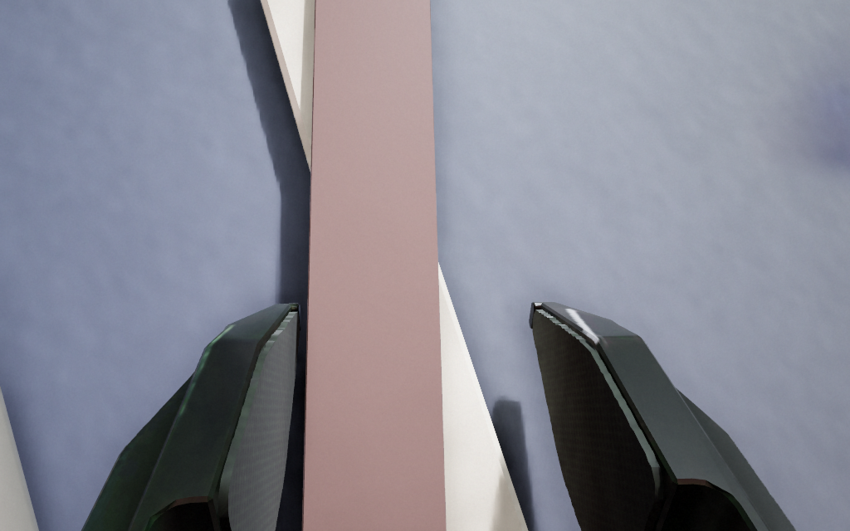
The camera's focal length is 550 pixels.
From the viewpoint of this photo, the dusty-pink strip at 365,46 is one hundred fifteen millimetres away.
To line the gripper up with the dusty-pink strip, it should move ten millimetres to the left and forty-seven millimetres up.
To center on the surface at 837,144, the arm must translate right.
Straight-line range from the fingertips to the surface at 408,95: forty-six millimetres.
